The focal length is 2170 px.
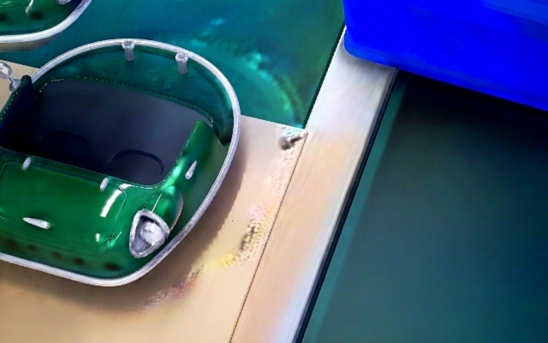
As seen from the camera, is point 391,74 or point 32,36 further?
point 391,74

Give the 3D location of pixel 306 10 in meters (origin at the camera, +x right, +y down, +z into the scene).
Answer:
(0.021, -0.101, 1.374)

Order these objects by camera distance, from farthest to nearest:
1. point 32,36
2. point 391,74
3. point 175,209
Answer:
1. point 391,74
2. point 175,209
3. point 32,36

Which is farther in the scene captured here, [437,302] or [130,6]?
[130,6]

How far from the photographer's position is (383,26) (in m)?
1.309

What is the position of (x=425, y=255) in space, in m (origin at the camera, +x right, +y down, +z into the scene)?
(0.087, 0.048, 1.247)

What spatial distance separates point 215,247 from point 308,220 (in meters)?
0.058

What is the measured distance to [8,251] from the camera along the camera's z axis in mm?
1212

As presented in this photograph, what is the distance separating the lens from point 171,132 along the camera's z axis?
1259 mm

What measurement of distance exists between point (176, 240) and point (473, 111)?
0.716 ft

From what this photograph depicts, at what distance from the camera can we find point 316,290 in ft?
4.040

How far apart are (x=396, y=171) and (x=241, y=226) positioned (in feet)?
0.340

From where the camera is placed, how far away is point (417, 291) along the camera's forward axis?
1231 mm

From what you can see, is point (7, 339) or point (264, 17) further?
point (264, 17)

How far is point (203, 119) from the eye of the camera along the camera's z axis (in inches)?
49.78

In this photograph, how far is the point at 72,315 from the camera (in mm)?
1213

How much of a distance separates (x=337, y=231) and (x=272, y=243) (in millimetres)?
40

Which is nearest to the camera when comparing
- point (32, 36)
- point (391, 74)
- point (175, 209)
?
point (32, 36)

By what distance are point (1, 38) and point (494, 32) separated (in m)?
0.316

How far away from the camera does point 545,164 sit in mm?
1291

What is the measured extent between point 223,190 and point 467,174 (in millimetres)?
146

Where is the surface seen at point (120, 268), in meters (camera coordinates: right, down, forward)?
(-0.085, 0.053, 1.196)

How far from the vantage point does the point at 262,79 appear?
133.6cm
